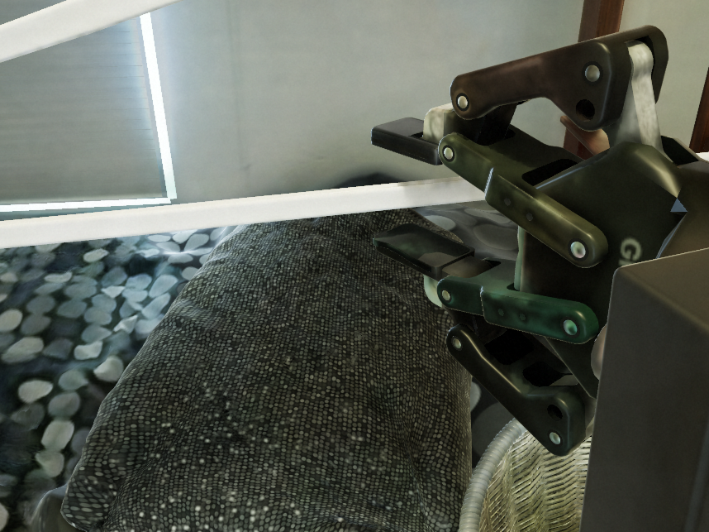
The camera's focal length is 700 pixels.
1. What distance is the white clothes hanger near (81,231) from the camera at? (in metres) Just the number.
0.261
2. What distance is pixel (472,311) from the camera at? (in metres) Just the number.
0.251
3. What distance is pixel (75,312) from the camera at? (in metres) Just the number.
1.084
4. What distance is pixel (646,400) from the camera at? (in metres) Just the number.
0.097
